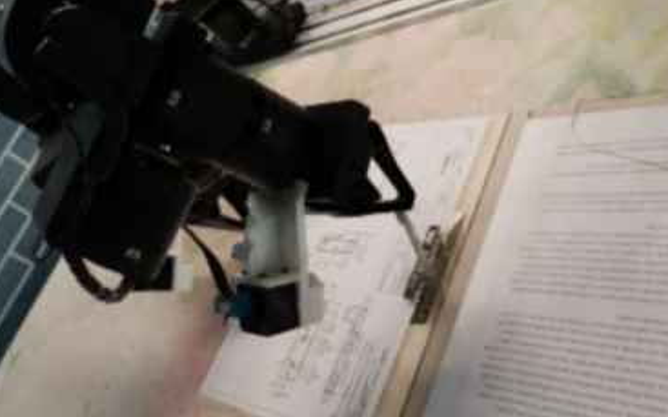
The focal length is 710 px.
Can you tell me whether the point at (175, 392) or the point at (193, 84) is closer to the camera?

point at (193, 84)

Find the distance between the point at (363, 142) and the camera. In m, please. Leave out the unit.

0.423

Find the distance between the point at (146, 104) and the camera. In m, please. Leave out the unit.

0.371

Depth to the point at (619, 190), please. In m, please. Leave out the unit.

0.473

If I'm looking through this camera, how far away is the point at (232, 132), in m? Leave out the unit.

0.392

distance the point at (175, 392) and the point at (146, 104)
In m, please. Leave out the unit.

0.399

